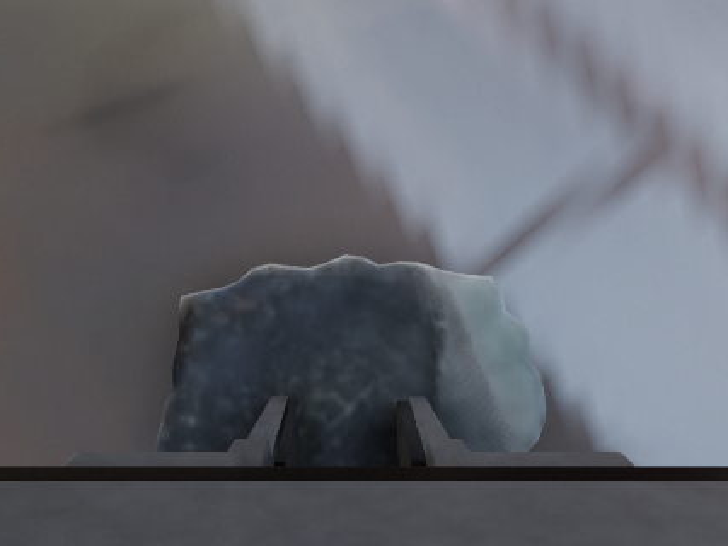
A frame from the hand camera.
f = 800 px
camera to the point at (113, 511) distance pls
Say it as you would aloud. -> Ninety millimetres
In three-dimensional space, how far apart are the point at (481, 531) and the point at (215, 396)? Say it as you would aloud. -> One hundred twenty-seven millimetres
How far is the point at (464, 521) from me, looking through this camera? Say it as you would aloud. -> Eighty-eight millimetres
